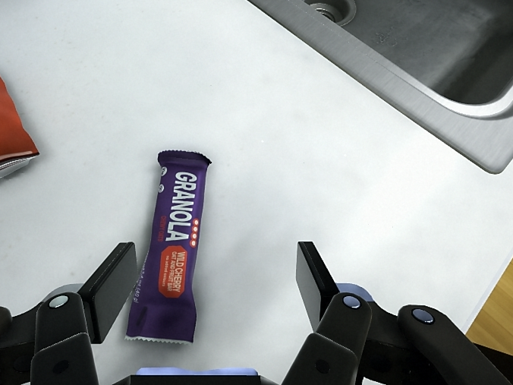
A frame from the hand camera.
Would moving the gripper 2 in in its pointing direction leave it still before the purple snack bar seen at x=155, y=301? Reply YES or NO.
NO
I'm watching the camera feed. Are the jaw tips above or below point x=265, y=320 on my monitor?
The jaw tips appear above point x=265, y=320 in the image.
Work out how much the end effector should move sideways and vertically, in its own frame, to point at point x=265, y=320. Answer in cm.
In the gripper's frame, pointing the fingers straight at point x=265, y=320 calls for a shift of 3.1 cm right and 8.3 cm down.
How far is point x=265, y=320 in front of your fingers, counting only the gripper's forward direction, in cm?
Roughly 3.9 cm ahead of the tips.
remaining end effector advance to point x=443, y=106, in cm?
Around 13.9 cm to go.
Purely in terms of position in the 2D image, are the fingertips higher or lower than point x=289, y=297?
The fingertips are higher in the 2D image.
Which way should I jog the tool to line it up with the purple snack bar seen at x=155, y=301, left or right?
The answer is left.
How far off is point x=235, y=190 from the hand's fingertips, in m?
0.095 m in a straight line.
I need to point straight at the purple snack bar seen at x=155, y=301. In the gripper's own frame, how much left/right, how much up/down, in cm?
It's 5.0 cm left and 6.4 cm down in the gripper's frame.
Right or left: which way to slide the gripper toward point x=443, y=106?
Right!
